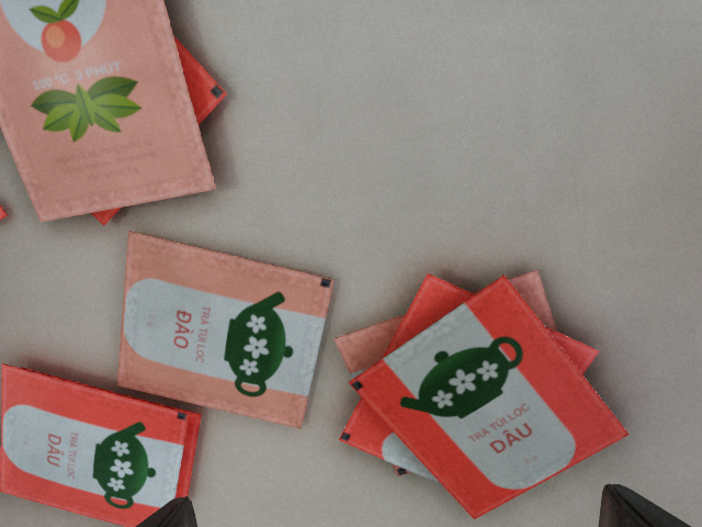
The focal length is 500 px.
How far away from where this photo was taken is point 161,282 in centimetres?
18.0

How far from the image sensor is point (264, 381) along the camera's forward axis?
18.9cm

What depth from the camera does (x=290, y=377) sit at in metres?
0.188

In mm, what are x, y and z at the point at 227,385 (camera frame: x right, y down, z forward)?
(-48, 47, 191)

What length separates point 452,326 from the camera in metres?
0.164

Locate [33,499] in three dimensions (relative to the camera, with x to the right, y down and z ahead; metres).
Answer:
(-0.136, 0.101, 0.213)

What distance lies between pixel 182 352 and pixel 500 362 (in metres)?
0.116

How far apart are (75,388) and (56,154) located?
9.0 centimetres

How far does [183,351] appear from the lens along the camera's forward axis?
7.36 inches

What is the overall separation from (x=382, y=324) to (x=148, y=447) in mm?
107

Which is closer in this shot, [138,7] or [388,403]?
[138,7]

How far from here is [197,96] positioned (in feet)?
0.519

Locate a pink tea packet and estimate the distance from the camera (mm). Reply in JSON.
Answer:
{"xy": [213, 303], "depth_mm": 180}

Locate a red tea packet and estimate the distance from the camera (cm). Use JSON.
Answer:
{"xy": [129, 438], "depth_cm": 19.6}

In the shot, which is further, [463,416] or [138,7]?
[463,416]

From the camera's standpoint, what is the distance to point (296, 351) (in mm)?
185

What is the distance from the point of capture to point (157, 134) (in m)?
0.157

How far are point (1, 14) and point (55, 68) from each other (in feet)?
0.072
